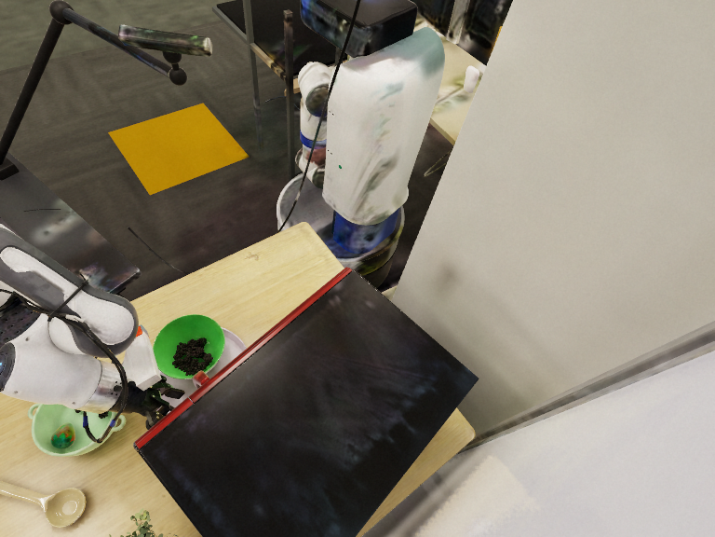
Question: Which of the two, the green bowl @ (211, 329) or the green plant @ (141, 528), is further from the camera?
Answer: The green bowl is more distant.

Question: Depth-wise, which is further back, point (87, 318) or point (70, 409)?
Answer: point (70, 409)

Question: How far off is the fruit @ (67, 434) from whoever took this picture in millimetres?
Answer: I'd say 855 millimetres.

Question: Not the pixel distance, the real one: how far is the beige spoon @ (63, 507) from the green plant @ (141, 528) in millimetres?
Answer: Roughly 261 millimetres.

Question: Find the distance between the green bowl @ (211, 329) and point (103, 483). Give it in millimetres.
Answer: About 369 millimetres.

Question: How do point (77, 293) and point (284, 349) compare, which is closer to the camera?
Answer: Point (77, 293).

Question: What's the depth to the beige spoon @ (63, 507) in millimetres?
Answer: Estimated at 818 millimetres.

